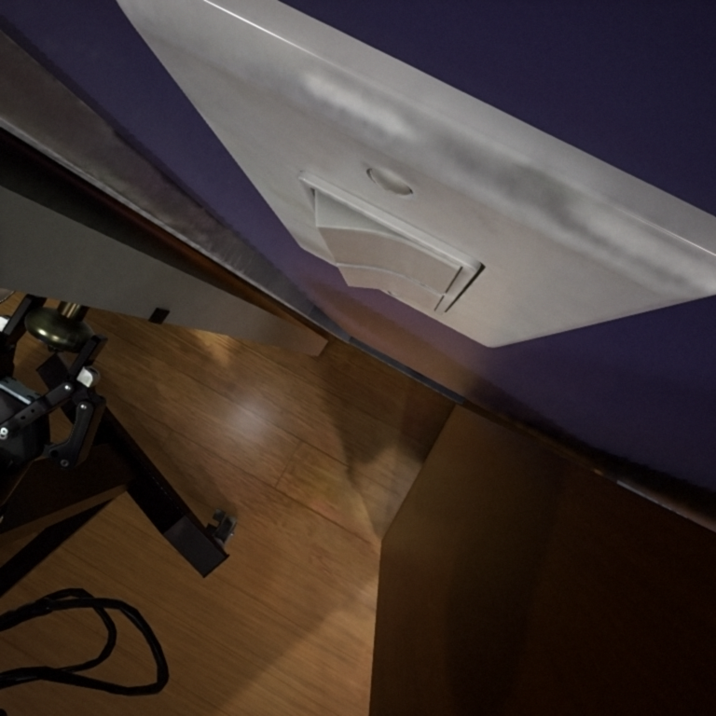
Operator: Depth-wise, which is further back, the point at 247,312 or the point at 524,233? Answer in a sentence.
Robot: Of the point at 247,312 and the point at 524,233, the more distant from the viewpoint is the point at 247,312.
Operator: I want to know how far the point at 423,377 is from the camera. Answer in a sentence.
Robot: The point at 423,377 is at a depth of 121.7 cm.
Operator: distance from the point at 446,571 to the point at 423,377? Answer in a sentence.
Robot: The real-world distance between the point at 446,571 and the point at 423,377 is approximately 61.7 cm.
